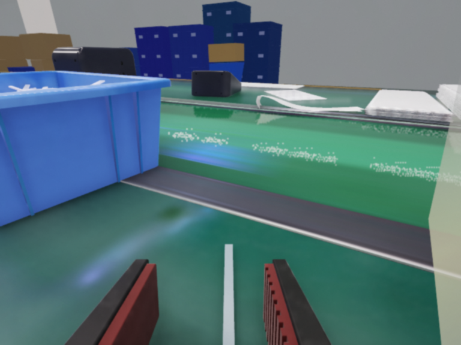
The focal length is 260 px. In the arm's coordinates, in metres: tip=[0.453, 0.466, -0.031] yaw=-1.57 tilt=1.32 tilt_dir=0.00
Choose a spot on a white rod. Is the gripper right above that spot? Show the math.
White rod: at (230, 318)
Spot straight below the gripper: (212, 333)
Error right in the picture ≈ 0.007 m
Error up in the picture ≈ 0.005 m
Picture right, in the arm's axes = (cos(yaw), sin(yaw)) = (cos(-1.57), sin(-1.57)) = (0.001, -1.000)
Picture up, in the arm's axes = (-sin(yaw), cos(yaw)) = (1.000, 0.001)
Move = error right × picture right + error up × picture up = 0.007 × (0.001, -1.000) + 0.005 × (1.000, 0.001) = (0.005, -0.007) m
New position = tip + move = (0.453, 0.466) + (0.005, -0.007) = (0.458, 0.459) m
Distance to move = √(0.005² + (-0.007)²) = 0.009 m
Lined up (within 0.02 m)? 0.009 < 0.02, so yes
